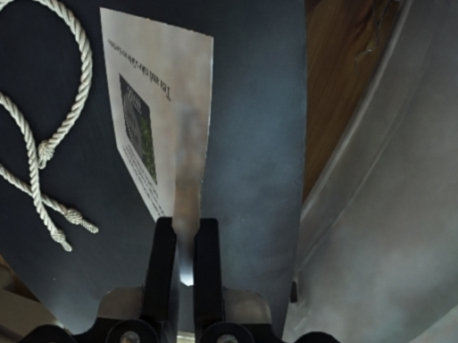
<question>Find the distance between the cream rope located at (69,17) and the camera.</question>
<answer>24.8cm.</answer>
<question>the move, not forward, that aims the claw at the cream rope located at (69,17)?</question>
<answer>12.5cm left, then 5.7cm up.</answer>
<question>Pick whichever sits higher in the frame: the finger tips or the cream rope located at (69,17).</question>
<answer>The cream rope located at (69,17).</answer>
